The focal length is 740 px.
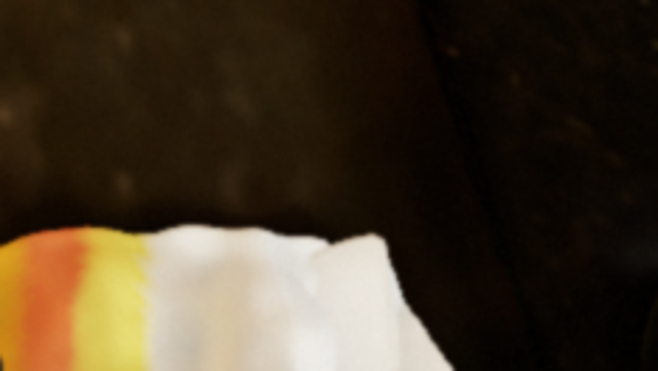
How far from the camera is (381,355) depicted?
6.44 inches

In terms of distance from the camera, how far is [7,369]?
0.129 m

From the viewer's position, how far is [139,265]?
0.521 feet

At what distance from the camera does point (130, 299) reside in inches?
6.08

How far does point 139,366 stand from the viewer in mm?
148

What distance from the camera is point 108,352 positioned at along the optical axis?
14.5cm

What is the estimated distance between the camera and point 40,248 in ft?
0.505
